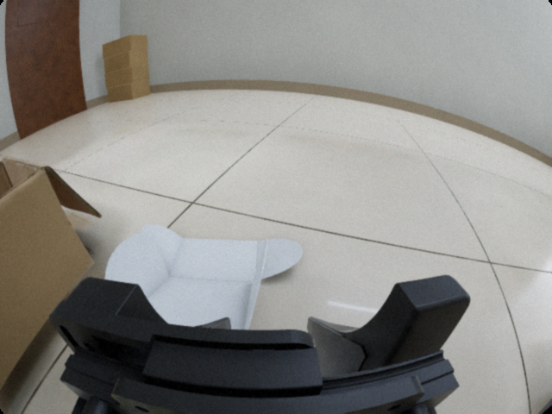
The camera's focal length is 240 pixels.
Depth reading at pixel (42, 172), in inches? No need to be exact. 7
Depth reading at pixel (187, 304), in inches? No need to be exact. 9
Depth reading at pixel (151, 257), in inches? No need to be exact. 10
Depth reading at pixel (388, 406), in inches? No need to be exact. 1
